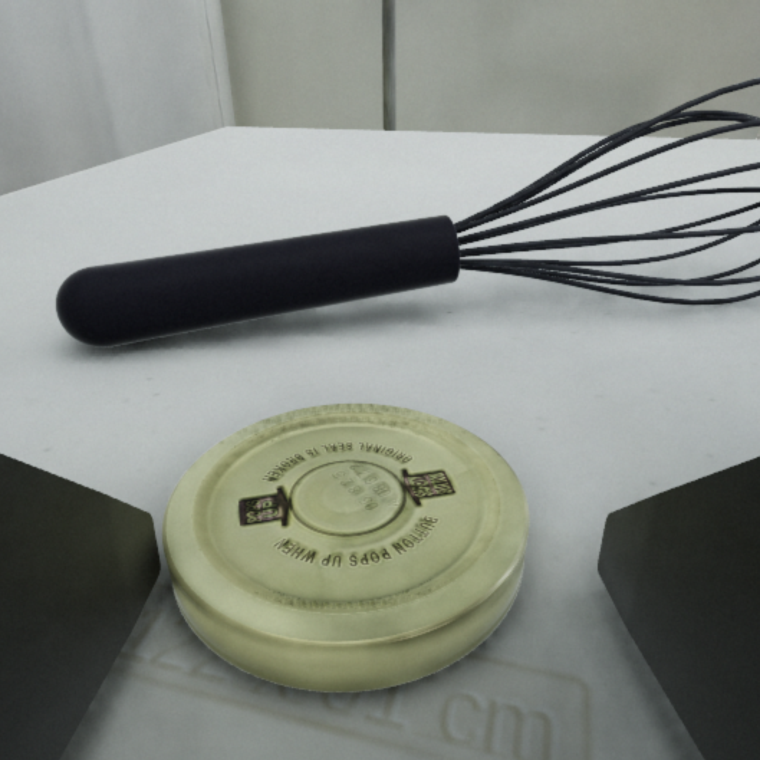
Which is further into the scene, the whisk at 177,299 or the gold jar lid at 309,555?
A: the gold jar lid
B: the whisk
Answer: B
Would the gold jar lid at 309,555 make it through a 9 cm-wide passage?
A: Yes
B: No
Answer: A
